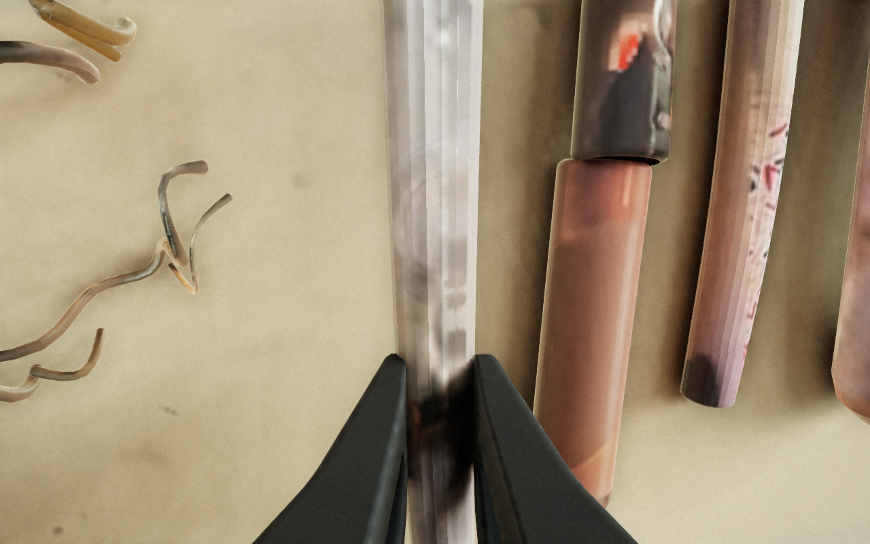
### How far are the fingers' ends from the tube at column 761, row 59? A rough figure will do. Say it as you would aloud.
nine centimetres

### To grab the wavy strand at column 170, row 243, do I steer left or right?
left

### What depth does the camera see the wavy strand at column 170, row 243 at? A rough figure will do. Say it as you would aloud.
ten centimetres

